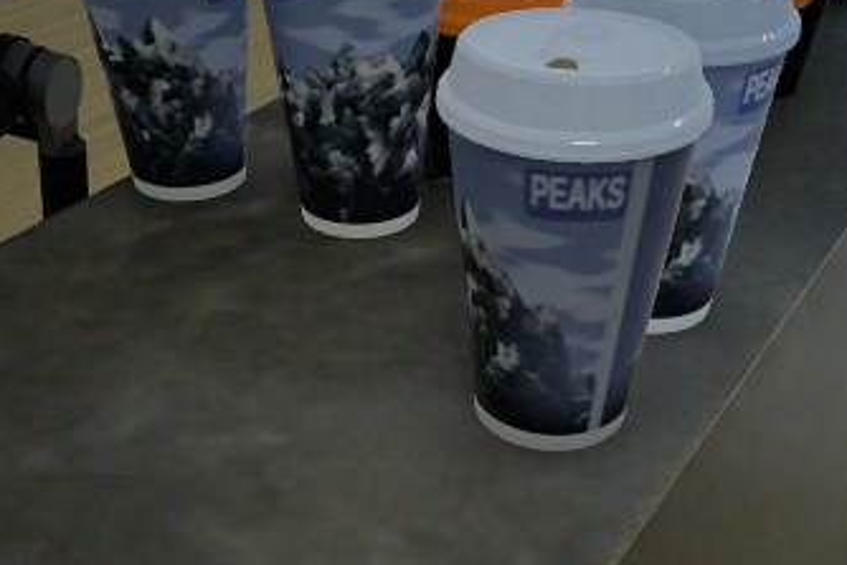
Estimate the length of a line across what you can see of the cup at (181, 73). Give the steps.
Real span ≈ 7.1 cm
Edges: (104, 77), (248, 71)
Apparent span = √((248 − 104)² + (77 − 71)²) = 144 px
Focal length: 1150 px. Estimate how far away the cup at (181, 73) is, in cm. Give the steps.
Distance = focal length × real span ÷ apparent span = 1150 × 7.1 ÷ 144 = 56.7 cm
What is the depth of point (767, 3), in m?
0.42
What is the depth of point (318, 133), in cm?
53.7
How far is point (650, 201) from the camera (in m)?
0.37
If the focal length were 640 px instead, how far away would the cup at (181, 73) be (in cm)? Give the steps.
Distance = focal length × real span ÷ apparent span = 640 × 7.1 ÷ 144 = 31.6 cm
